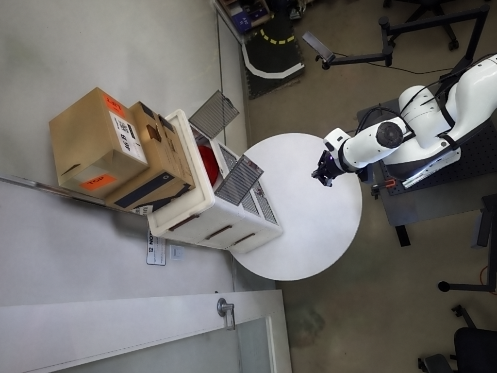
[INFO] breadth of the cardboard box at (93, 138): 0.298 meters
